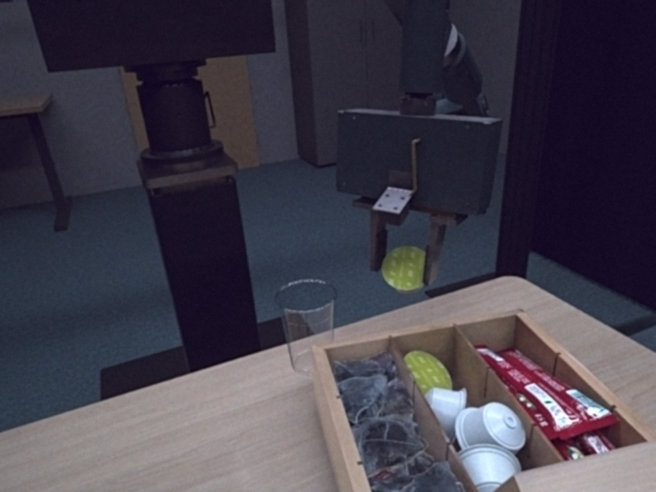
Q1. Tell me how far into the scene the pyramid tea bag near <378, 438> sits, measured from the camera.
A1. Around 371 millimetres.

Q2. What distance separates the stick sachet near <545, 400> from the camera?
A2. Around 398 millimetres.

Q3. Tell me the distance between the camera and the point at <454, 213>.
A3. Around 444 millimetres.

